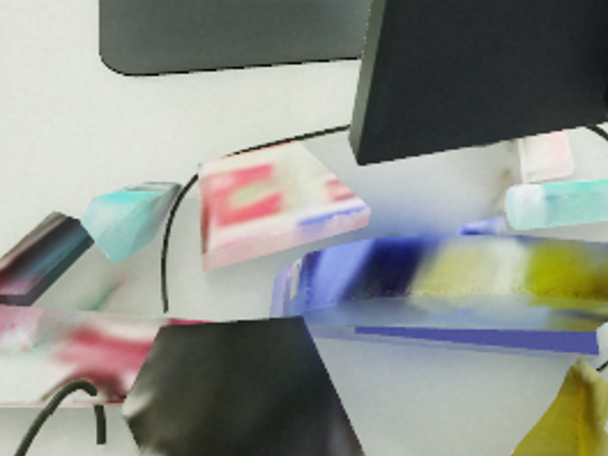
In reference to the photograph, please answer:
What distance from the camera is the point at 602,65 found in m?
0.250

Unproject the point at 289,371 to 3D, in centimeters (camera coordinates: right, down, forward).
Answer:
(-0.4, 4.9, 28.6)

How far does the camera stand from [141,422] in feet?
0.896

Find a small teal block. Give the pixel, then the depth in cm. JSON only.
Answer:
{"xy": [137, 226], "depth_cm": 32.5}

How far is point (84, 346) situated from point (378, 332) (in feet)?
0.367

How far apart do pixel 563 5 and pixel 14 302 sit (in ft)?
0.774

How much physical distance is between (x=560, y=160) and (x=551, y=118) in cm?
10.8

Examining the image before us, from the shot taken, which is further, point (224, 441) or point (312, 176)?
point (312, 176)

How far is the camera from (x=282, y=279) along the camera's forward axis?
0.326 m

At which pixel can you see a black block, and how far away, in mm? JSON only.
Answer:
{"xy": [284, 447], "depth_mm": 270}

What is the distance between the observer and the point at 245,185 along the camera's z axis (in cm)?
34.5

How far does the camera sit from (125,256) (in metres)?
0.340

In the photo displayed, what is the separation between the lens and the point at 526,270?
278 mm

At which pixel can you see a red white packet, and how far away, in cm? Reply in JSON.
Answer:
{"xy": [233, 187], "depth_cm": 34.4}

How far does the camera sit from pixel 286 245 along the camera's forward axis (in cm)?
34.3

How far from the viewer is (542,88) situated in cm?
25.3

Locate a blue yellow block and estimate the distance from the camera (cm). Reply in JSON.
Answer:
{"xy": [482, 309], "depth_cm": 28.6}

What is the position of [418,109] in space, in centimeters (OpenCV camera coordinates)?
(3.7, -3.9, 24.5)

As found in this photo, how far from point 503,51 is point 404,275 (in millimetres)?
94
